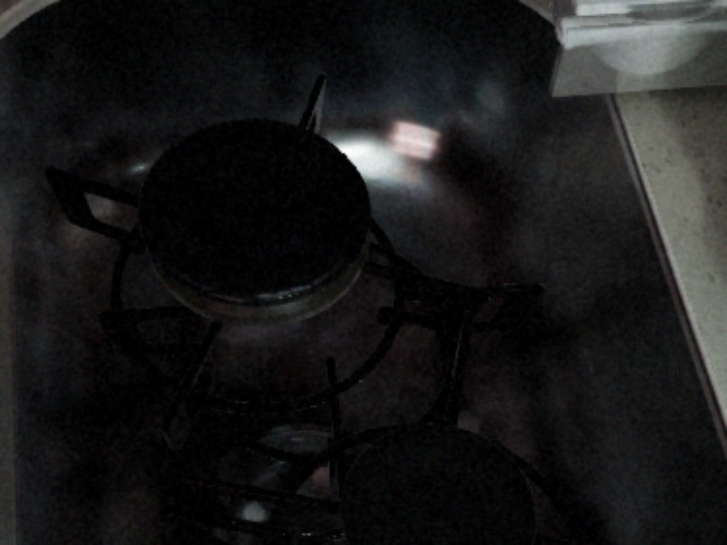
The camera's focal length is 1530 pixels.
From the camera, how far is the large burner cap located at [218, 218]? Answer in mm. 655 mm.
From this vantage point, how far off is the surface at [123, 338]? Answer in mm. 687 mm.
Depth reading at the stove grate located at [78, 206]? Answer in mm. 705 mm.
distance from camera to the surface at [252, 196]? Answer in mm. 662 mm.
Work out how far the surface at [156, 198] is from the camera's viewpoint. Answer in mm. 657 mm.
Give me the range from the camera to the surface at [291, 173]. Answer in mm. 672 mm.
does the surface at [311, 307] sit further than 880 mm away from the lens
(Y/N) N.
